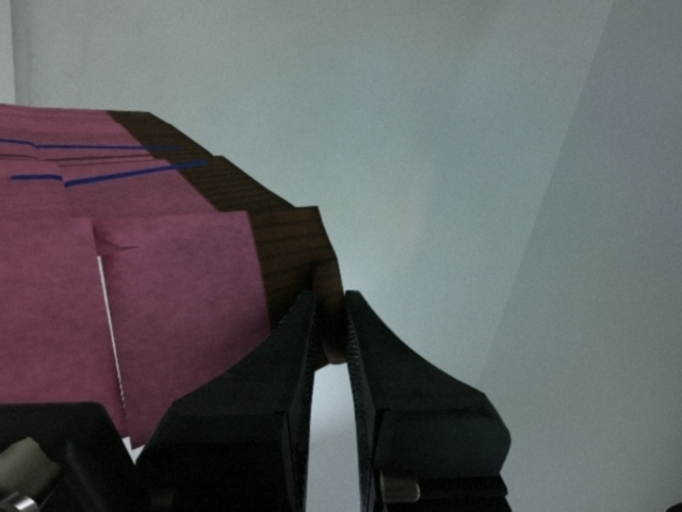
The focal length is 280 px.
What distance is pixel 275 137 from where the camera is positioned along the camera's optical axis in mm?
590

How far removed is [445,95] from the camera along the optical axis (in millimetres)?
624

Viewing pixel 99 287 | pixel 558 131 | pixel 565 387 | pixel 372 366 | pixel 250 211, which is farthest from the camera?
pixel 565 387

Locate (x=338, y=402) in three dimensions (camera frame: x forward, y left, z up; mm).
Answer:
(785, 8, -417)

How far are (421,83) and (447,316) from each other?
1.916 feet

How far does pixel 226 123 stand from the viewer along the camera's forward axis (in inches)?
22.41

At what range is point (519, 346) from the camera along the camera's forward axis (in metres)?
0.837

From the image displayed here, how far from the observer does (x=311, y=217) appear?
0.126 m

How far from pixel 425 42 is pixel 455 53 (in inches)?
2.88

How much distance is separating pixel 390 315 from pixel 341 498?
642 millimetres

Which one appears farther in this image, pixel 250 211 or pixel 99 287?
pixel 250 211

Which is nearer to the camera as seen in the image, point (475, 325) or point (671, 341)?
point (475, 325)

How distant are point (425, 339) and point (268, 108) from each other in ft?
2.298

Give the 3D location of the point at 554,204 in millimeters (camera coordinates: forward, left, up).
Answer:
(736, -570, 138)

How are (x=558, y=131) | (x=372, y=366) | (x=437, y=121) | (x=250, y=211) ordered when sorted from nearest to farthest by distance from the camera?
(x=372, y=366) < (x=250, y=211) < (x=437, y=121) < (x=558, y=131)

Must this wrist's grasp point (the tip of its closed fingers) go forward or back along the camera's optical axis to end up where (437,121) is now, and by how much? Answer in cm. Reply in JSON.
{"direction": "forward", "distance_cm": 51.7}

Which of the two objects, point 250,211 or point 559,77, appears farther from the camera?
point 559,77

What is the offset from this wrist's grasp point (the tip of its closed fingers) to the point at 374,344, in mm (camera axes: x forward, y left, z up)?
(-42, -13, -2)

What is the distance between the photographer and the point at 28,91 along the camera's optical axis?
50.7 cm

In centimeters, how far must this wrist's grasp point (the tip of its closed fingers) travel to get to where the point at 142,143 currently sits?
15.2

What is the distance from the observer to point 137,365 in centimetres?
9.0

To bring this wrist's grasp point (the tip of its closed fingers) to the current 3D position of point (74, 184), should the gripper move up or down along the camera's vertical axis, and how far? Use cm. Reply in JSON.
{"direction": "up", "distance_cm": 5.2}

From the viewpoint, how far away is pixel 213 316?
0.335 feet

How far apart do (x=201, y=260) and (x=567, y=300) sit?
1.032m

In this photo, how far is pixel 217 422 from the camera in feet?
0.144

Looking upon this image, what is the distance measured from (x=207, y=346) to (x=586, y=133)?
3.164 ft

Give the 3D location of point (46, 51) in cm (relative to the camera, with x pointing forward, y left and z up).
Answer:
(49.7, 53.1, 36.8)
